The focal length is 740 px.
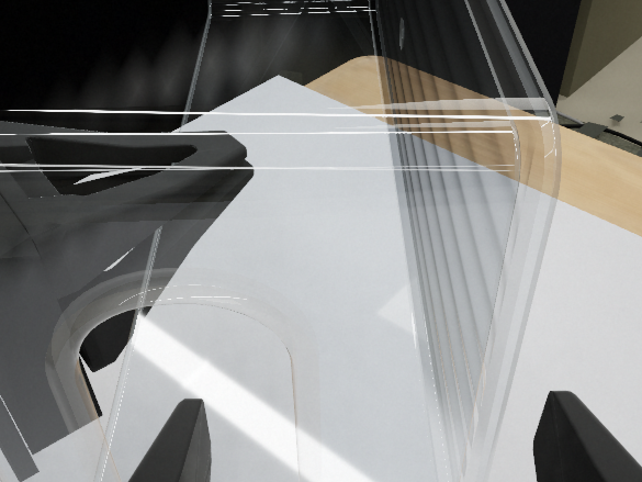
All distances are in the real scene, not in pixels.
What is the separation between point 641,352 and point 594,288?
0.044m

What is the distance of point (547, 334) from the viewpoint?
35.1 centimetres

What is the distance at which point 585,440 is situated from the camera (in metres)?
0.091

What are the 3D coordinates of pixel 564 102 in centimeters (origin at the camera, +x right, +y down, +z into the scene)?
(59.9, -34.0, 181.9)

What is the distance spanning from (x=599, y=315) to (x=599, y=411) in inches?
2.29

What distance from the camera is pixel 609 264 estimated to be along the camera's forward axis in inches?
15.26

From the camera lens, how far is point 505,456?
301mm

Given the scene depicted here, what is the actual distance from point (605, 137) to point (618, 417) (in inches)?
59.37

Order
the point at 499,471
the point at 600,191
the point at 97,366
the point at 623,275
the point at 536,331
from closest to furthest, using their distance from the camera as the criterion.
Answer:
the point at 97,366, the point at 499,471, the point at 536,331, the point at 623,275, the point at 600,191

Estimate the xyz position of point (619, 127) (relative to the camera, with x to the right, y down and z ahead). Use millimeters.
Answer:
(699, -265, 1733)

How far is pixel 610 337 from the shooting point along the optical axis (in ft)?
1.146

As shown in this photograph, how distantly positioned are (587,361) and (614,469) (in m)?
0.269

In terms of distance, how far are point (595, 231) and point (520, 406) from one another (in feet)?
0.439

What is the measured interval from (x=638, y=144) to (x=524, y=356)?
1488 millimetres

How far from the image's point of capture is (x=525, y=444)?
30.6 cm

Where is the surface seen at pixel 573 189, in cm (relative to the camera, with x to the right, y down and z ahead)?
(15.9, -3.3, 46.6)

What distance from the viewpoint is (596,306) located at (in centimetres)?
36.4

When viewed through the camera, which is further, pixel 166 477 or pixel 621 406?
pixel 621 406

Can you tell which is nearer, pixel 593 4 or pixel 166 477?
pixel 166 477

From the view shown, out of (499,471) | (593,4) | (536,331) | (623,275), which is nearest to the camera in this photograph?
(499,471)

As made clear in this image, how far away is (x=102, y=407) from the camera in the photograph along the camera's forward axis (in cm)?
32.0

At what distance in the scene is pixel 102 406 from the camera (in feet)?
1.052

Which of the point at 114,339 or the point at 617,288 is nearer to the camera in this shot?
the point at 114,339
